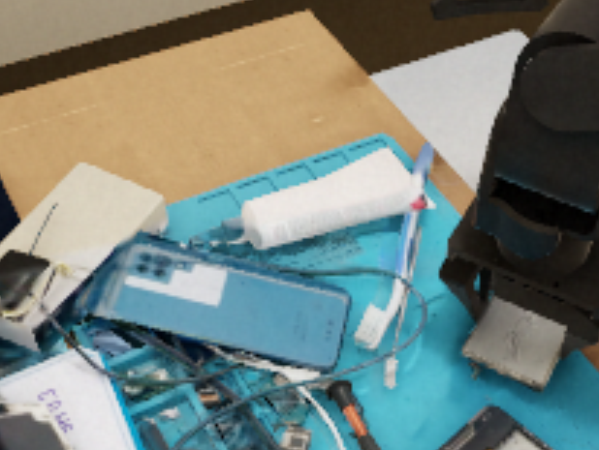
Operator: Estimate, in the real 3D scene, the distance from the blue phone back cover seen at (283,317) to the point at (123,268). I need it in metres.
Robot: 0.112
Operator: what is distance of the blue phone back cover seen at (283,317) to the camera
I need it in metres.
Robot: 0.670
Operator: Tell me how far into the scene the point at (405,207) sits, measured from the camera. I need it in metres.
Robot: 0.738
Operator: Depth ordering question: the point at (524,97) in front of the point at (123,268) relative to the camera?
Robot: yep
